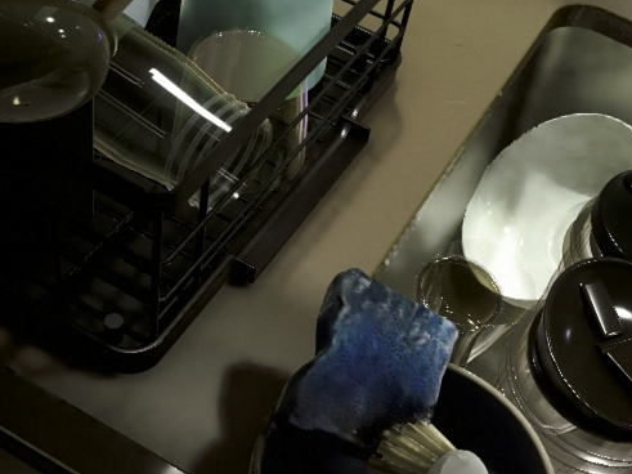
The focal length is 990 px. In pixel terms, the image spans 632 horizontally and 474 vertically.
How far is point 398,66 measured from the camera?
2.039 ft

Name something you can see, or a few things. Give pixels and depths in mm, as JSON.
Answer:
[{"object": "blue scrubber", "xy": [373, 383], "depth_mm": 414}, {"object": "black dish rack", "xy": [184, 259], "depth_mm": 513}]

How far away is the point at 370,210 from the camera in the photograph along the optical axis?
1.844 ft

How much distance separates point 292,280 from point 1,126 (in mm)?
175

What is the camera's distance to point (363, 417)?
40.6 cm

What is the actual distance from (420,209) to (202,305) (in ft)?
0.489

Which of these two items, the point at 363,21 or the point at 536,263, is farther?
the point at 536,263

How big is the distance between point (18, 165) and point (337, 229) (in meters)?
0.187

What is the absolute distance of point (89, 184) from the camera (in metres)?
0.402

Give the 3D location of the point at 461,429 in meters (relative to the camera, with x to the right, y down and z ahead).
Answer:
(0.068, 0.090, 0.462)

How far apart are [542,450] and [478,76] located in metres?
0.306

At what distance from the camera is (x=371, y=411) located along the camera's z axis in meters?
0.408

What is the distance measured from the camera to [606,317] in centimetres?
51.2

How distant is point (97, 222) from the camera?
0.521 meters

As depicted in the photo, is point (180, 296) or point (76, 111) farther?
point (180, 296)

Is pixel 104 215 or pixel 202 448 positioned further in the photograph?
pixel 104 215

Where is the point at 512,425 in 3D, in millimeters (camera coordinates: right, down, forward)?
(88, 84, 439)

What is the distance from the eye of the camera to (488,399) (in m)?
0.444
